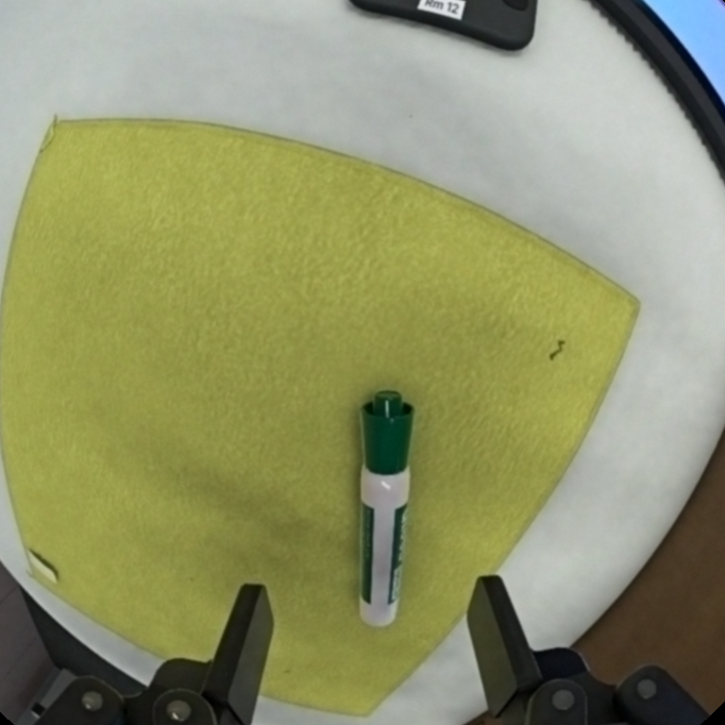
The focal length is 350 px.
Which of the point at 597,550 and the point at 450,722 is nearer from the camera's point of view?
the point at 597,550

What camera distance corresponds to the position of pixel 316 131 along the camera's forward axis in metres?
0.114

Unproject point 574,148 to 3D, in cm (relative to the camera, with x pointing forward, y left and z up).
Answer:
(11.4, -9.4, 9.3)

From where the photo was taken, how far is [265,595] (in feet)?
0.255

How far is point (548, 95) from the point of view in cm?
10.8

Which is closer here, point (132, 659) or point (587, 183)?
point (587, 183)

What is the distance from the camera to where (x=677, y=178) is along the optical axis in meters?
0.113

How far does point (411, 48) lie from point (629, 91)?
11.9cm

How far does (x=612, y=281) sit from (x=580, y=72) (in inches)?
4.18

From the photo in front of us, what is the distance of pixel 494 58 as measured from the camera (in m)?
0.105

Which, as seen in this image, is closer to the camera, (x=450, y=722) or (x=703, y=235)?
(x=703, y=235)

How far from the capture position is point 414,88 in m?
0.110

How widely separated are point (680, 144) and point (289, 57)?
210 millimetres

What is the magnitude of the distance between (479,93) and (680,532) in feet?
0.945

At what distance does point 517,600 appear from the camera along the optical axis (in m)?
0.165

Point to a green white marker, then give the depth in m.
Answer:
(385, 539), 0.125 m

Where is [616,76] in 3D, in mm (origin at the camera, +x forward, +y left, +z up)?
(102, -133, 147)

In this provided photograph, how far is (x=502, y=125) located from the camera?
4.44 inches
